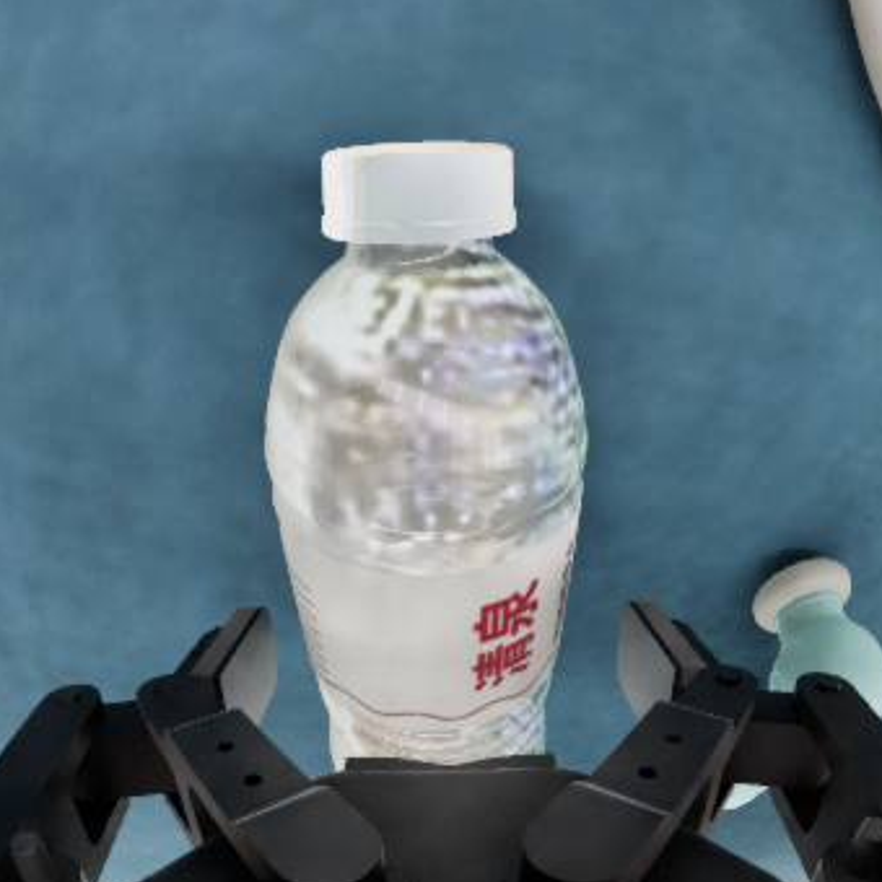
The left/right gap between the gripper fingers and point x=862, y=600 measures 6.0 inches to the right.
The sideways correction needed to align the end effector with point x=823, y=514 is 4.6 inches to the right.
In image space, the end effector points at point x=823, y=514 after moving up.
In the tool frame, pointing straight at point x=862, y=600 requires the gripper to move down.
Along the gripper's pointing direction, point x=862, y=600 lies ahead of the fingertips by 1.5 inches.
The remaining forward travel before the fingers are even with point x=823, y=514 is 0.9 inches.
